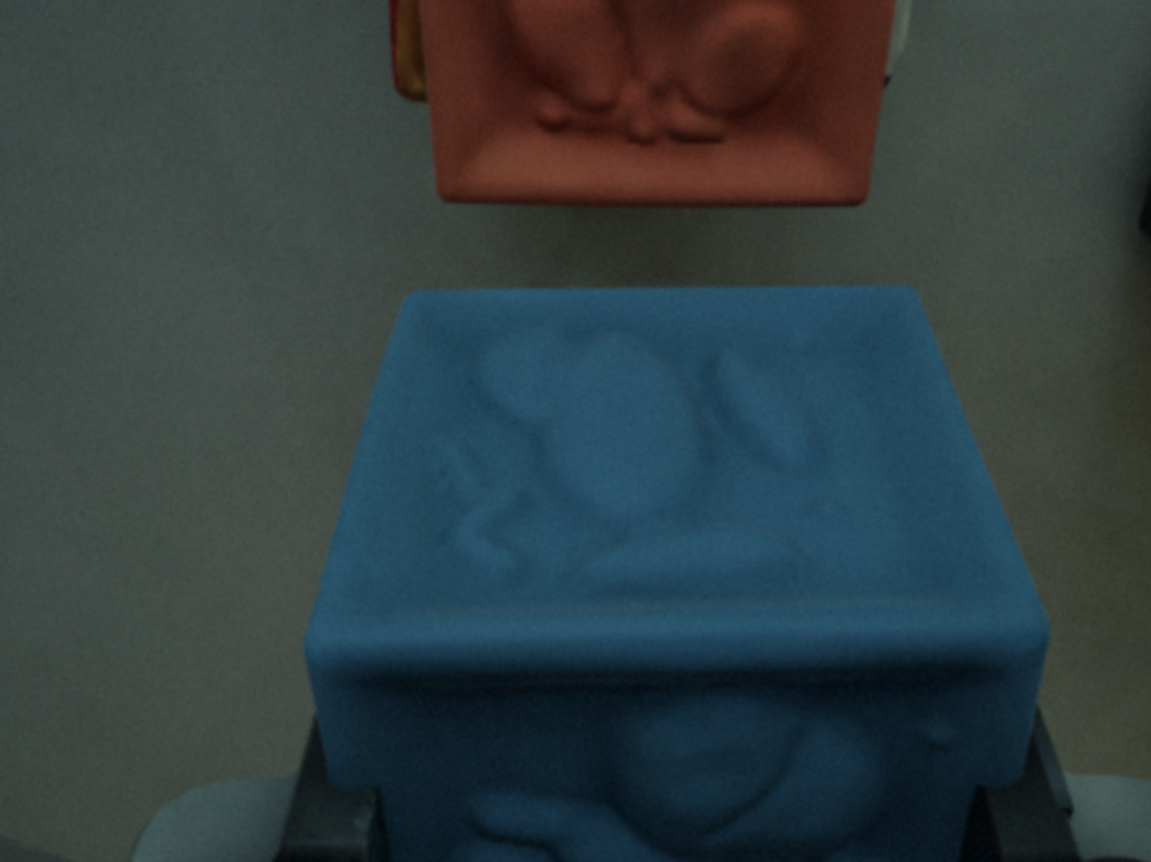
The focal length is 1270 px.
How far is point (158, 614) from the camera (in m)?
0.370
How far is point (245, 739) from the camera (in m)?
0.403
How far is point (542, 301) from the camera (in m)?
0.132
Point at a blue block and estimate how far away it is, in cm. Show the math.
Pixel: (564, 717)
Opposite edges: (309, 620), (1046, 620)
Apparent size = 1046 - 309 = 737 px
True size ≈ 5.3 cm
Depth = focal length * true size / apparent size = 1270 * 5.3 / 737 = 9.1 cm
